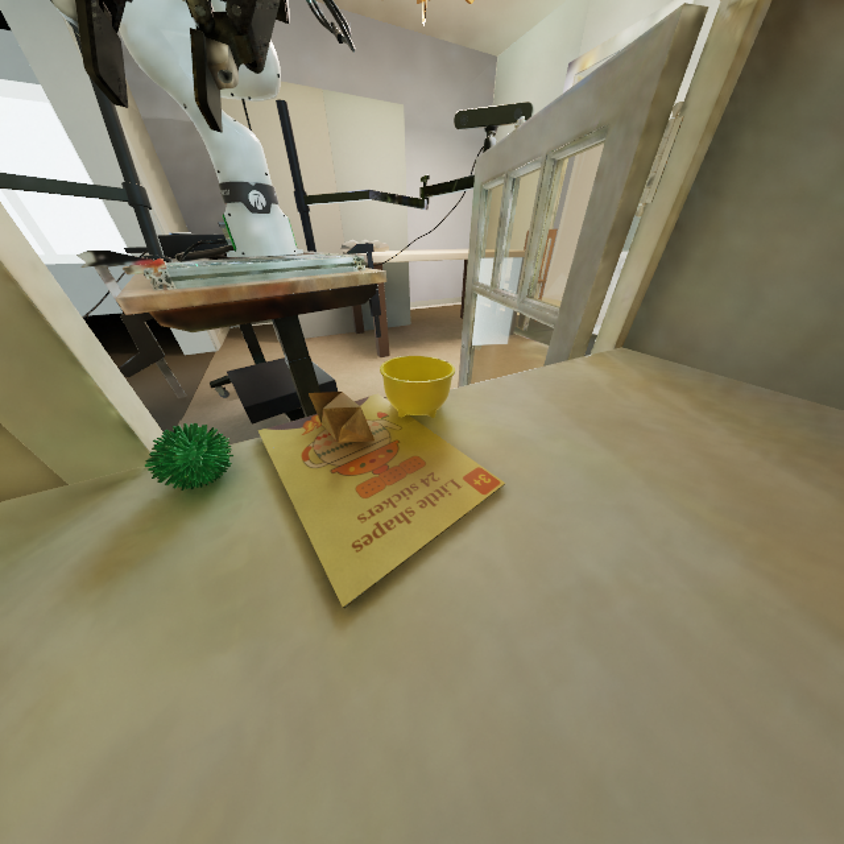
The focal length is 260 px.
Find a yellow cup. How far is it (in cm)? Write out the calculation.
Location: (408, 389)
Endpoints: (384, 387), (450, 387)
Size in pixels = 450 − 384 = 66 px
Real size ≈ 5.1 cm
Distance from the camera = focal length × real size ÷ size in pixels = 260 × 5.1 ÷ 66 = 20.1 cm
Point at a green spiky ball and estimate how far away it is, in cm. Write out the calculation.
Location: (198, 462)
Endpoints: (178, 487), (202, 424)
Size in pixels = √((202 − 178)² + (487 − 424)²) = 67 px
Real size ≈ 3.6 cm
Distance from the camera = focal length × real size ÷ size in pixels = 260 × 3.6 ÷ 67 = 14.0 cm
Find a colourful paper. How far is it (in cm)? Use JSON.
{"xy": [414, 497], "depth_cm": 14.6}
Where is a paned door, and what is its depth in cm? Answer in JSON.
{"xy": [525, 317], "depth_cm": 50.5}
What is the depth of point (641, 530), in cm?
13.1
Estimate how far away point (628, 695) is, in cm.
8.4
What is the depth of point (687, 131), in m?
0.25
